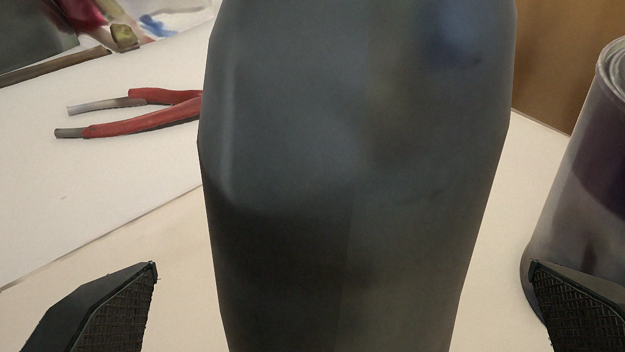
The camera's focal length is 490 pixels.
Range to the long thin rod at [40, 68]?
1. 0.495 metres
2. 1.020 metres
1.
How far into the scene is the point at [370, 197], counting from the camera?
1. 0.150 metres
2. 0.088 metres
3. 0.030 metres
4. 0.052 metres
2.
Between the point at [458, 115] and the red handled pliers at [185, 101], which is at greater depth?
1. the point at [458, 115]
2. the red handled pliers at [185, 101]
2.
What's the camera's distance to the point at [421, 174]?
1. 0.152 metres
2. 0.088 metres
2.
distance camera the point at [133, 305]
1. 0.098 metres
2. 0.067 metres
1.
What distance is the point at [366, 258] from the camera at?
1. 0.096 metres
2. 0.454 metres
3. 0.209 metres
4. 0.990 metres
1.
